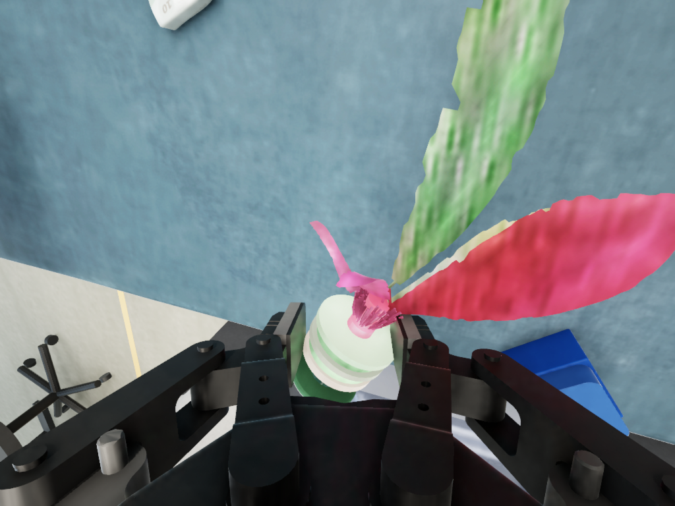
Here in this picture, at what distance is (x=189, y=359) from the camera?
10.1 centimetres

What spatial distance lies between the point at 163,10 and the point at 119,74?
84 mm

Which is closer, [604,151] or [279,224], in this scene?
[604,151]

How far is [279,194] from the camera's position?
0.30 metres

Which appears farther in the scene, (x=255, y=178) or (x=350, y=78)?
(x=255, y=178)

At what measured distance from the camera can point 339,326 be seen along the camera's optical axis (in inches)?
5.61

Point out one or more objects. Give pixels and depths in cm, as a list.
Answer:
- feathered shuttlecock (351, 329): 14.3 cm

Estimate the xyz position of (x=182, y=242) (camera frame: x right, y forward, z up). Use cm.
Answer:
(-16.8, 35.1, 1.2)

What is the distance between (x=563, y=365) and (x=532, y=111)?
9.14 inches

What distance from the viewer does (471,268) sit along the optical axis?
0.11m

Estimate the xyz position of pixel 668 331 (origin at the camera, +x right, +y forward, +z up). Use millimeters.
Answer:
(265, 258, -63)

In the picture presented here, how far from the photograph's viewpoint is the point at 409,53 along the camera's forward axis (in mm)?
230

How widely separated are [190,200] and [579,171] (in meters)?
0.34

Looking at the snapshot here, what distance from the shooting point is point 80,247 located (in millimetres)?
395

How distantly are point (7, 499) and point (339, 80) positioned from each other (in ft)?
0.88

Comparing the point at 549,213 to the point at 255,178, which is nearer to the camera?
the point at 549,213

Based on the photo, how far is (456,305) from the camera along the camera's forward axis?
121 mm

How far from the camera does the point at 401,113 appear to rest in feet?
0.81
